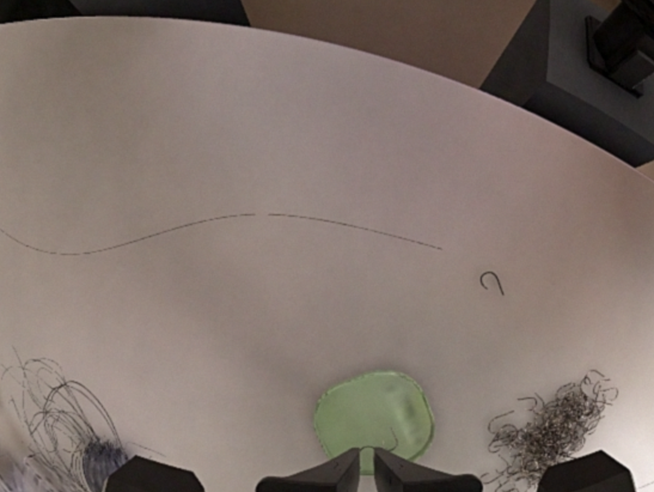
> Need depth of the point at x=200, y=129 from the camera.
7.9 inches
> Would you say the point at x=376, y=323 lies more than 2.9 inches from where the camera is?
Yes
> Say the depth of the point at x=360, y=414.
6.9 inches
